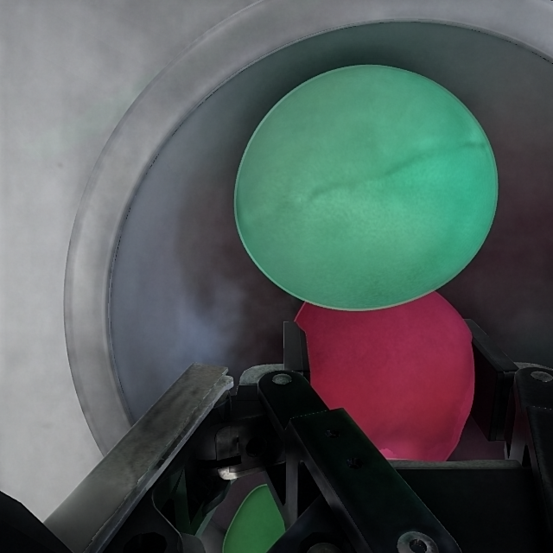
The 3D distance between the round green toy at [337, 229] and the surface at [549, 122] comes to 74 mm.
The 3D distance between the surface at [466, 550] and the surface at [3, 95] comes to 131 mm.
The 3D distance between the surface at [111, 53] and the surface at [413, 496] comes to 111 mm.
The 3D distance between the surface at [453, 469] and the surface at [99, 532] comes to 63 mm.
Of the surface at [99, 532] and the round green toy at [337, 229], the more distant from the viewpoint is the round green toy at [337, 229].
Comparing the surface at [413, 496] and the surface at [3, 95], the smaller distance from the camera belongs to the surface at [413, 496].
Of the two, the surface at [466, 550] and the surface at [111, 53], the one nearest the camera is the surface at [466, 550].
